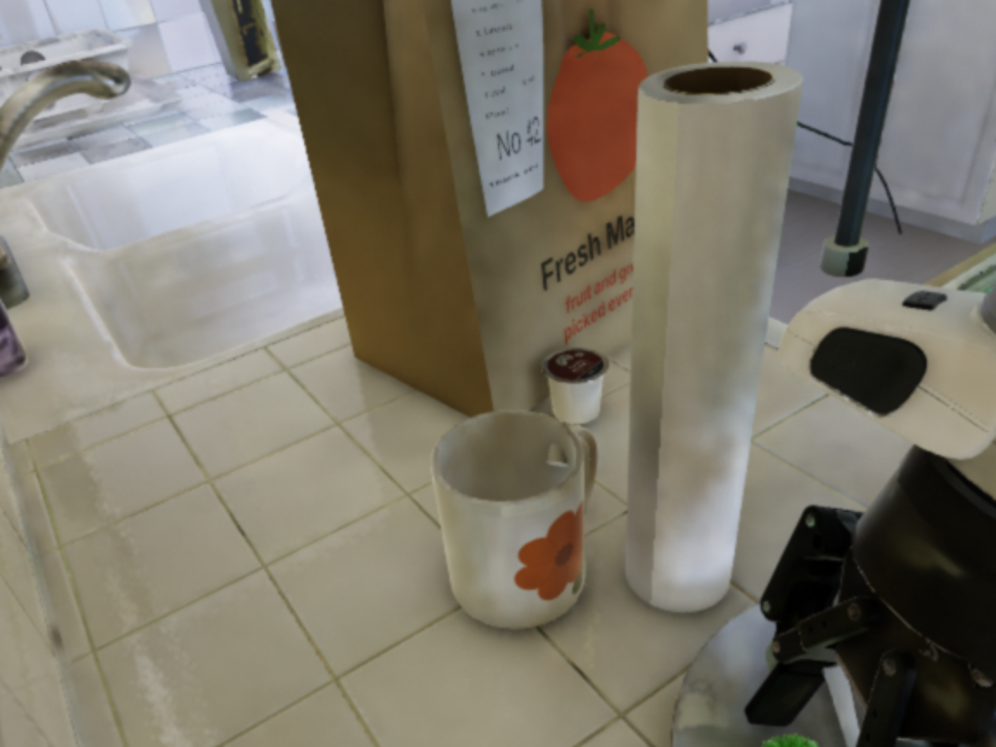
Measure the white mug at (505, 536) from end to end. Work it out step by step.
True size ≈ 12.5 cm
Edges: (495, 625), (520, 410)
Size in the image = √((520 − 495)² + (625 − 410)²) = 216 px
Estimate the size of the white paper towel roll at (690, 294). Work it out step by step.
True size ≈ 27.9 cm
Edges: (646, 603), (724, 62)
Size in the image = √((724 − 646)² + (603 − 62)²) = 547 px
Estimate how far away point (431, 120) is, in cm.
49.2
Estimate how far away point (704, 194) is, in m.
0.299
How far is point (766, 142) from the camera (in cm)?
28.8
